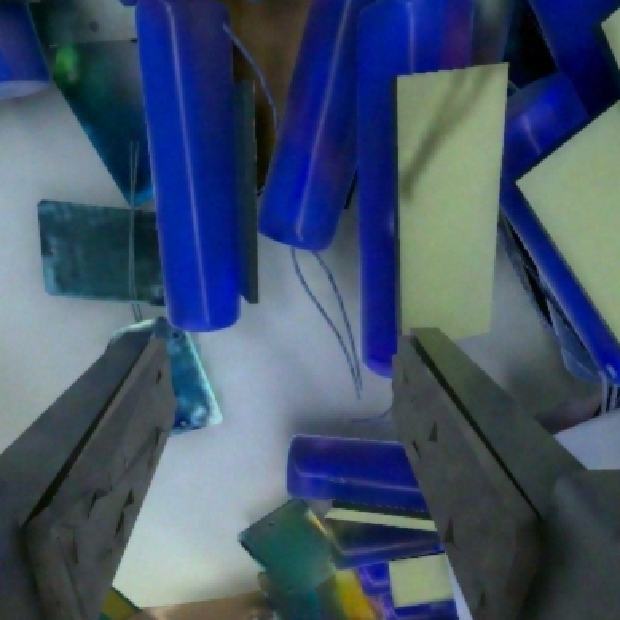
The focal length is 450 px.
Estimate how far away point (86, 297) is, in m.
0.12
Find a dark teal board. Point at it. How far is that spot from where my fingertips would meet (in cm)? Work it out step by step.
Where the fingertips would meet: at (282, 377), depth ≈ 7.3 cm
Dark teal board: at (70, 230), depth ≈ 11.3 cm
Forward = object depth − fingertip depth = 11.3 − 7.3 = 4.0 cm
Right of the fingertips ≈ -5.3 cm
Down from the fingertips ≈ -3.3 cm
Straight-line distance = √(forward² + right² + down²) = √(4.0² + (-5.3)² + (-3.3)²) = 7.4 cm
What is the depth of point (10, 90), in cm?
9.6
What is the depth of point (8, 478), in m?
0.04
